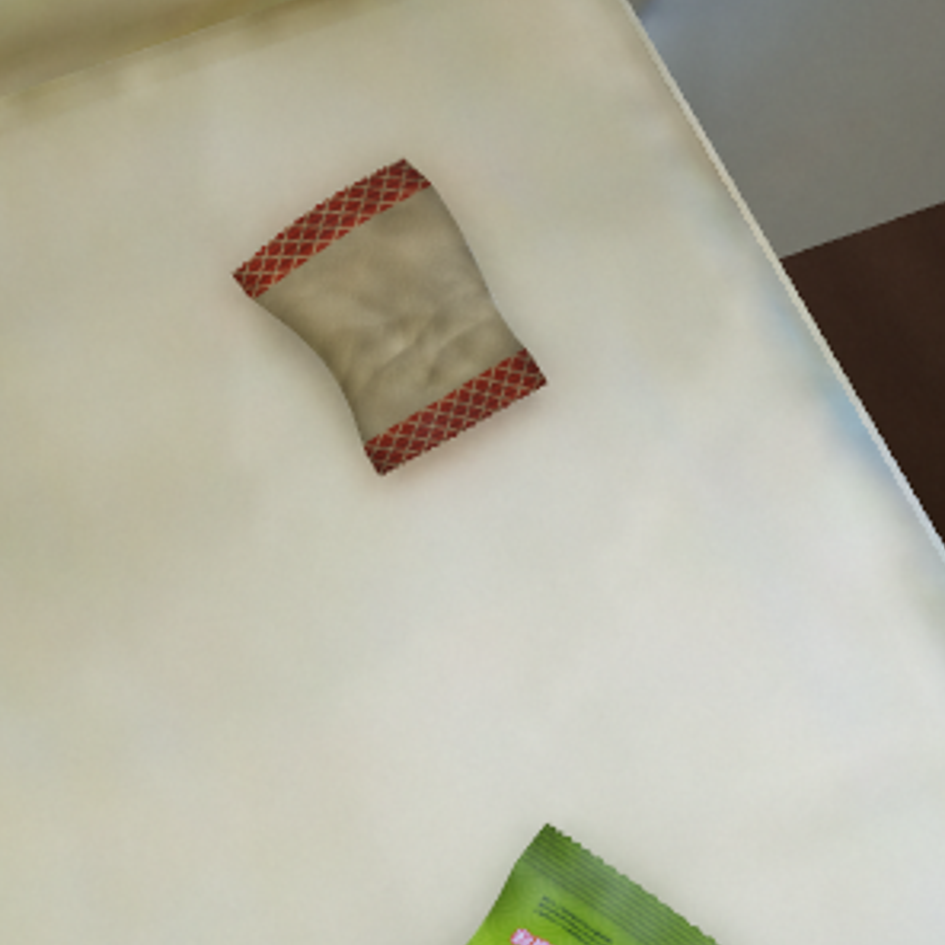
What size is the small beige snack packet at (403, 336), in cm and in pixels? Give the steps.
Physical size ≈ 7.6 cm
Endpoints: (316, 205), (465, 429)
Apparent size = sqrt((465 - 316)^2 + (429 - 205)^2) = 269 px
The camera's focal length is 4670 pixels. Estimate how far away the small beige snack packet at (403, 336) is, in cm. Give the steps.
Depth = focal length * physical size / apparent size = 4670 * 7.6 / 269 = 131.9 cm
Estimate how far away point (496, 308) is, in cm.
125.1
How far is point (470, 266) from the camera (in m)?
1.26
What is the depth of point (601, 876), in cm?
116.9
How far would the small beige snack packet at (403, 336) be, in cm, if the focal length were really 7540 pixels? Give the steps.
Depth = focal length * physical size / apparent size = 7540 * 7.6 / 269 = 213.0 cm
